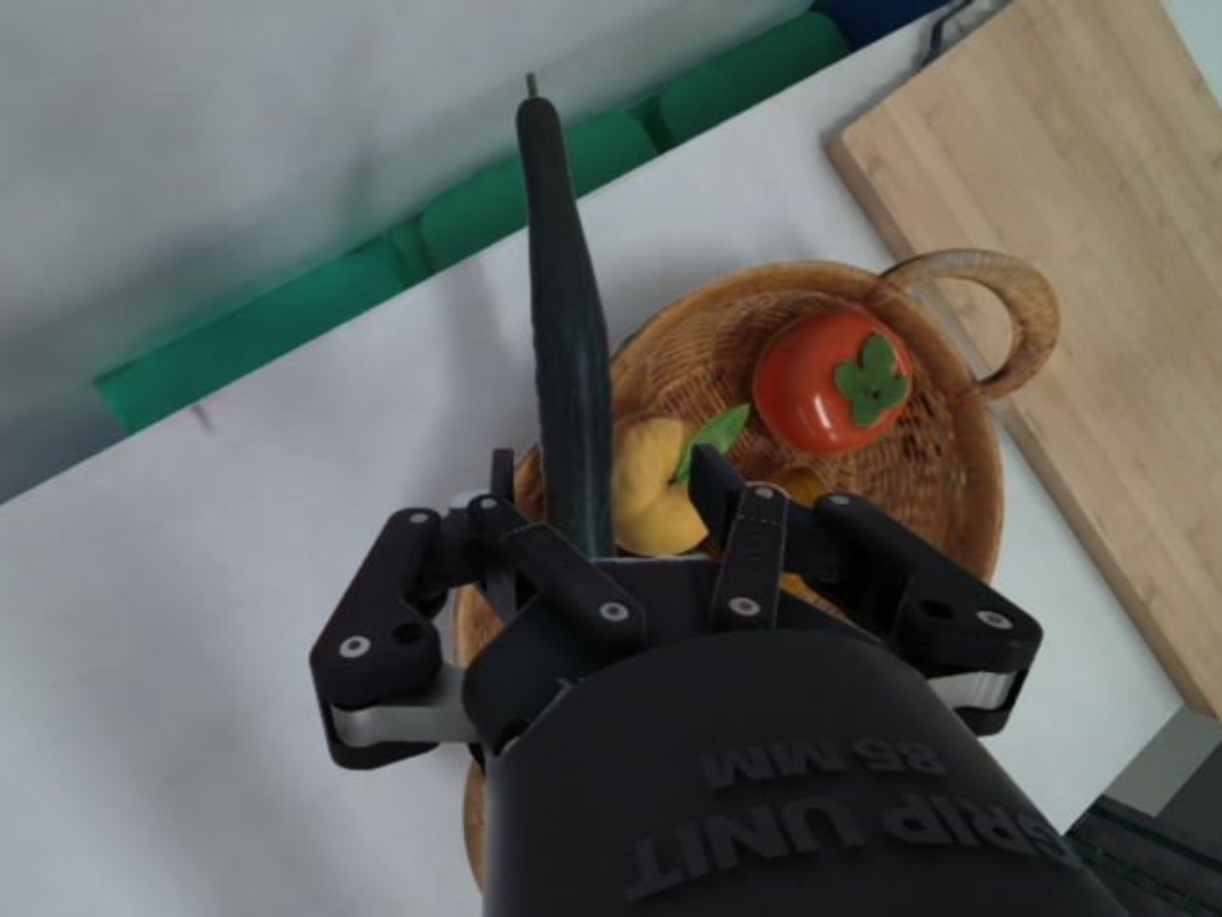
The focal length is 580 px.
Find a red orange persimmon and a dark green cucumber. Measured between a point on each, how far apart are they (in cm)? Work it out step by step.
Red orange persimmon: at (808, 398), depth ≈ 32.9 cm
Dark green cucumber: at (543, 157), depth ≈ 23.9 cm
Offset in the image plane ≈ 17.8 cm
Depth offset = 32.9 − 23.9 = 9.0 cm
Total distance = √(offset in the image plane² + depth offset²) = √(17.8² + 9.0²) = 19.9 cm
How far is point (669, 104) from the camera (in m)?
0.630
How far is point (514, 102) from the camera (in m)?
0.510
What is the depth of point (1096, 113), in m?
0.465
